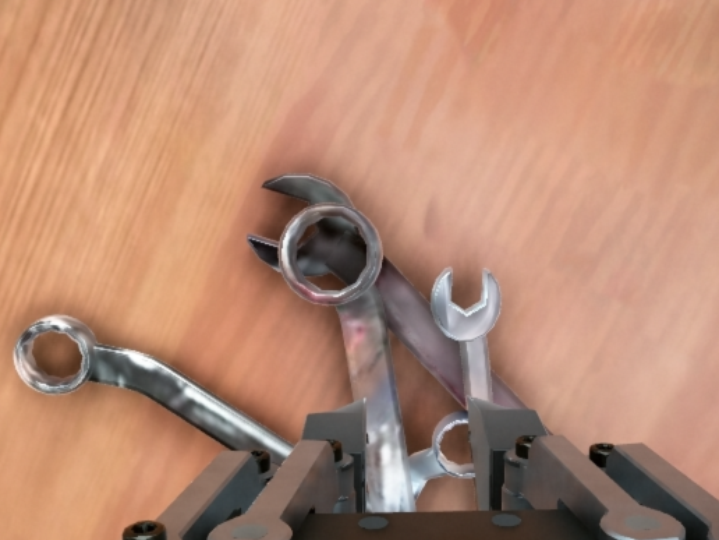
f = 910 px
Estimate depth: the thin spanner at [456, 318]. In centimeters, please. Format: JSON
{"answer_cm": 25.6}
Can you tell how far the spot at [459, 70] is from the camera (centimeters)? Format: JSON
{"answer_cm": 26.3}
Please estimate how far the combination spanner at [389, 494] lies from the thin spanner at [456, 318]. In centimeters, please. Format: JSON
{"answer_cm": 5.6}
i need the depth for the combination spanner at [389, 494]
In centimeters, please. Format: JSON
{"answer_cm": 26.8}
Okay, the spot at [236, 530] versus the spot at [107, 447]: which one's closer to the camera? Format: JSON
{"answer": "spot at [236, 530]"}
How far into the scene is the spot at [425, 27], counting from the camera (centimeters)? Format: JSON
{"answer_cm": 26.2}
